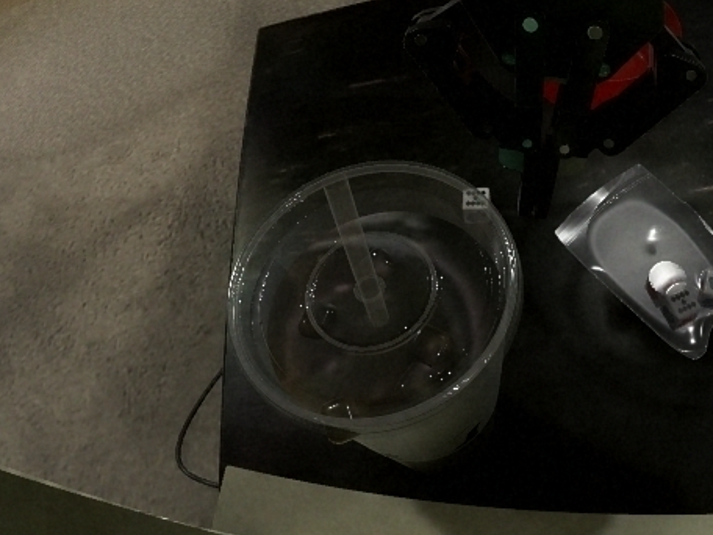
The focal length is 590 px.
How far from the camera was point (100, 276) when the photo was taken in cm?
94.0

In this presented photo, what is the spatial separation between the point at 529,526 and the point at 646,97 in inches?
6.85

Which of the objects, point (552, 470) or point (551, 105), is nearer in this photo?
point (552, 470)

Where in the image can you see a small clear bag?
[655, 249]

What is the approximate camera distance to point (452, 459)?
250 mm

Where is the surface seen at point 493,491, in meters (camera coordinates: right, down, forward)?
(0.067, 0.114, 0.279)

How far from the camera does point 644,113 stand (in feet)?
0.71

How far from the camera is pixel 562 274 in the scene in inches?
12.85

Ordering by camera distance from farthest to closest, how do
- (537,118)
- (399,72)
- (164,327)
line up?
(164,327) > (399,72) > (537,118)

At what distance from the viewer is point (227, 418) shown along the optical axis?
33.6cm

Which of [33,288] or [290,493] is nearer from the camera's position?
[290,493]

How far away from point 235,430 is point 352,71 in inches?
11.40

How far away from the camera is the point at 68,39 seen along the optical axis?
56.26 inches

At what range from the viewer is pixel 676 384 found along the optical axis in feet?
0.91

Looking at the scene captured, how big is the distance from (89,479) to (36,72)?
1.14 m

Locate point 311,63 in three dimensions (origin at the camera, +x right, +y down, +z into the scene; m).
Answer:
(-0.039, -0.170, 0.475)

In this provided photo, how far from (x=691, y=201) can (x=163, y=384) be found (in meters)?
0.71

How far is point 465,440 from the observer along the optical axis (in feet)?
0.74
